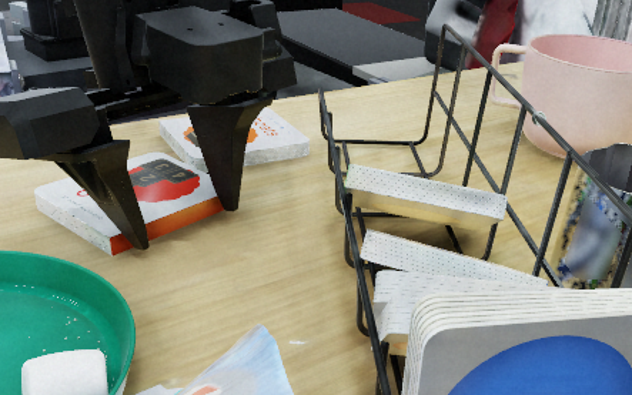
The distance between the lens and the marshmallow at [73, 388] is 0.29 m.
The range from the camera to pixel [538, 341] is 0.21 m.
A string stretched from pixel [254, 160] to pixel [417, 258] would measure 0.26 m.
